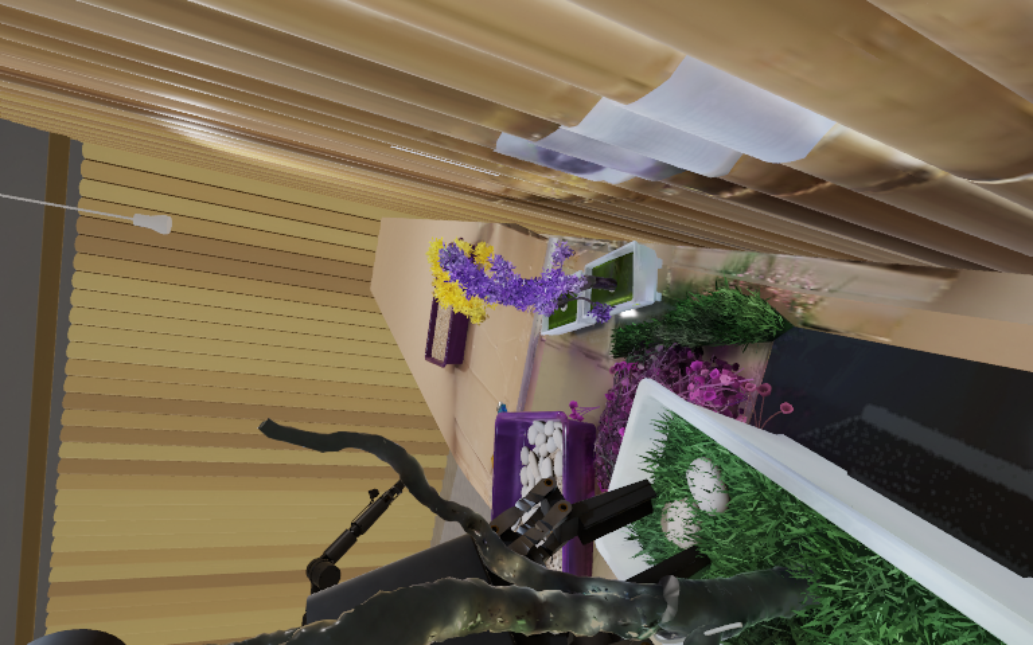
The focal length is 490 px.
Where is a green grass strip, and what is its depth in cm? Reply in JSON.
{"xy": [737, 309], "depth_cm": 40.1}
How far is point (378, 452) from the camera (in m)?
0.234
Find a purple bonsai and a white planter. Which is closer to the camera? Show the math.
Purple bonsai: pixel (612, 292), depth ≈ 54.8 cm
White planter: pixel (833, 544), depth ≈ 22.4 cm
Comparison: 22.4 < 54.8
Closer to the camera: white planter
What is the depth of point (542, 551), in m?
0.308
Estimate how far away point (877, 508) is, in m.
0.252
